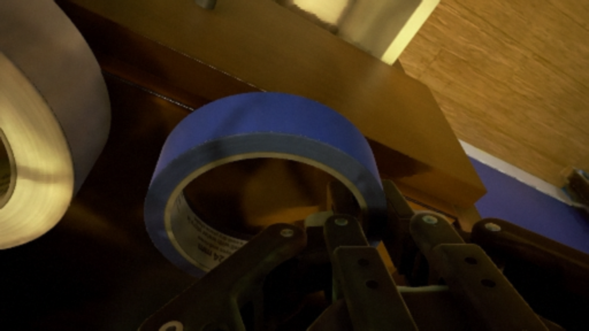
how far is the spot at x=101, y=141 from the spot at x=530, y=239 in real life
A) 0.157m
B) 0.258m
A) 0.157m
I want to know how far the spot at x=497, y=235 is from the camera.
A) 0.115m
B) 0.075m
A) 0.115m
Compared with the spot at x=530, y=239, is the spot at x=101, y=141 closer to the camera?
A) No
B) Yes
A) No
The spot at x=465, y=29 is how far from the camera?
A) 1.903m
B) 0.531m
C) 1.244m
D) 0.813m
C) 1.244m
